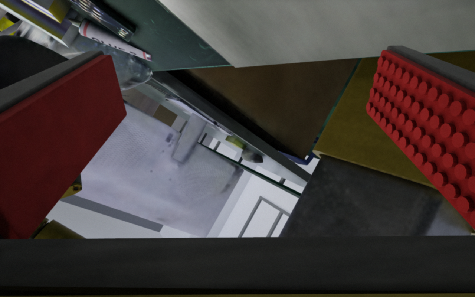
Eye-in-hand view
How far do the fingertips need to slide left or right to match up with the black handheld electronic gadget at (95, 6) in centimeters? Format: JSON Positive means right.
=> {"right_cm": -19.7}
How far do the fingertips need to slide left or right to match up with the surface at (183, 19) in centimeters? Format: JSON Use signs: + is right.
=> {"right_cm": -5.9}
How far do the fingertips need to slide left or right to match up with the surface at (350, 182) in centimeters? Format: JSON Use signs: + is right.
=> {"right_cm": 10.7}
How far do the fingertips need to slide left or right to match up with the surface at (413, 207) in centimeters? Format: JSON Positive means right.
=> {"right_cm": 13.8}
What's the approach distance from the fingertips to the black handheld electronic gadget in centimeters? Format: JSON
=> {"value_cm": 31.1}
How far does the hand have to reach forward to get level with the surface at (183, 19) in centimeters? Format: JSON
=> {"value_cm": 20.6}
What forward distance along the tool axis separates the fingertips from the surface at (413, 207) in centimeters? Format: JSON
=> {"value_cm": 5.4}
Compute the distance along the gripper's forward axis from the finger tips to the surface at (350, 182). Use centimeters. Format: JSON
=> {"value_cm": 10.1}
